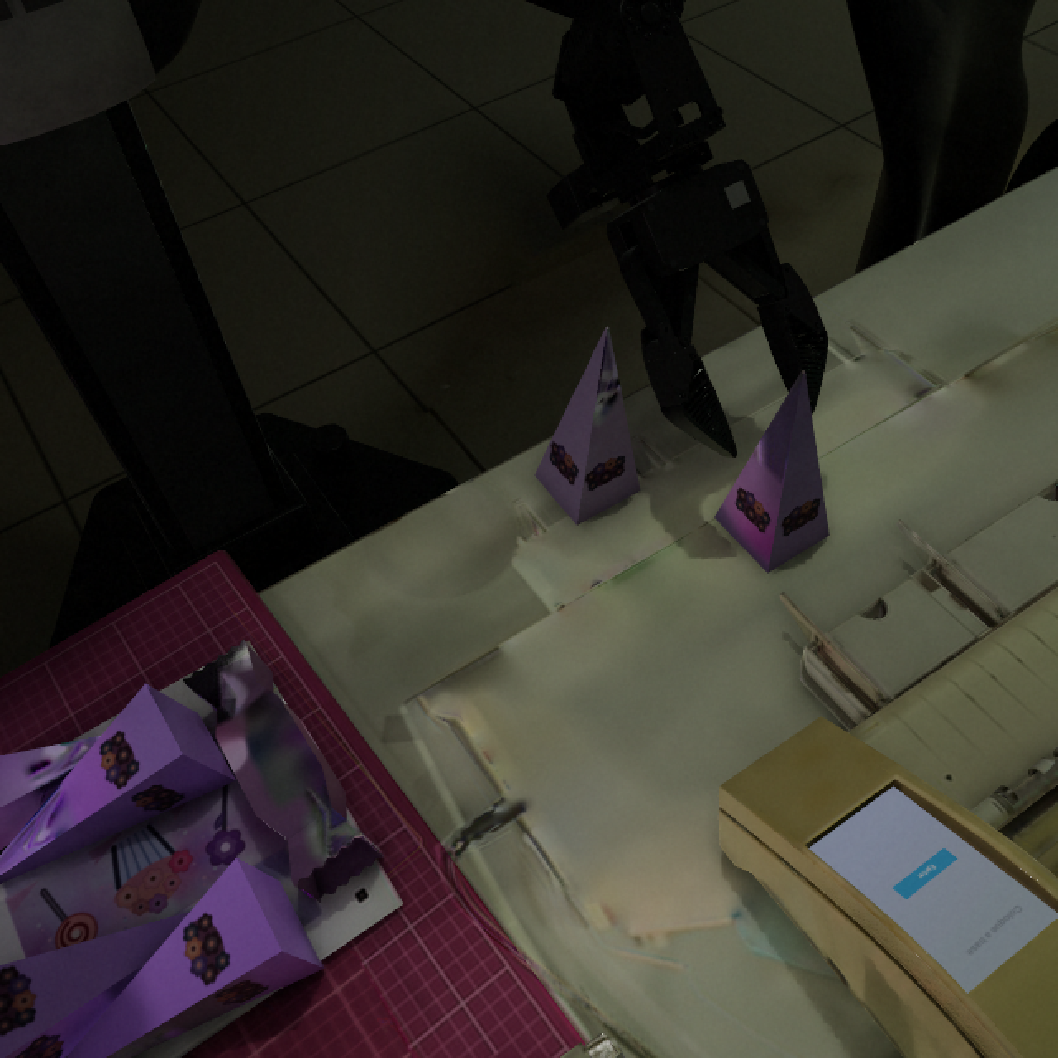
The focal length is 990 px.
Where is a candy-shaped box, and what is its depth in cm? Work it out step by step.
Pixel: (262, 731)
Edges: (212, 661), (347, 883)
Apparent span = sqrt((347 - 212)^2 + (883 - 661)^2) = 260 px
Real span: about 15.6 cm
Depth = focal length * real span / apparent span = 990 * 15.6 / 260 = 59.4 cm
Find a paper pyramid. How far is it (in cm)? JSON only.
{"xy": [772, 521], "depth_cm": 65.2}
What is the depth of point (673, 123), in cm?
56.4
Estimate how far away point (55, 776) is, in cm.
58.6
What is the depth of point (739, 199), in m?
0.598
